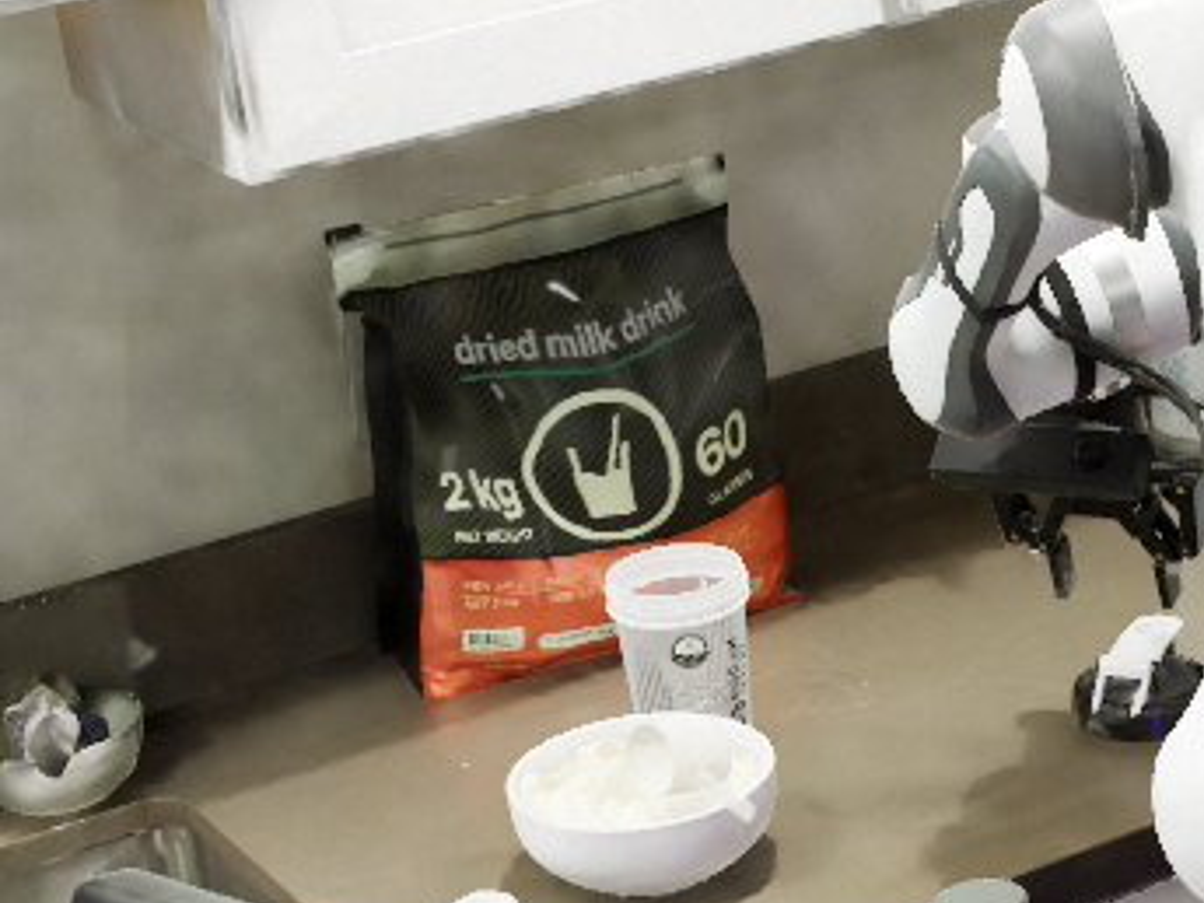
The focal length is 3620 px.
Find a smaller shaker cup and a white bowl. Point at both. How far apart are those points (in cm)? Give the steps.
Smaller shaker cup: at (705, 600), depth ≈ 229.9 cm
White bowl: at (712, 838), depth ≈ 216.4 cm
Gap across the image ≈ 15.1 cm
Depth gap = 229.9 - 216.4 = 13.5 cm
Straight-line distance = √(gap across the image² + depth gap²) = √(15.1² + 13.5²) = 20.3 cm
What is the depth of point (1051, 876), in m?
2.211
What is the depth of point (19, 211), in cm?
239.7
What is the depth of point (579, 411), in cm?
247.4
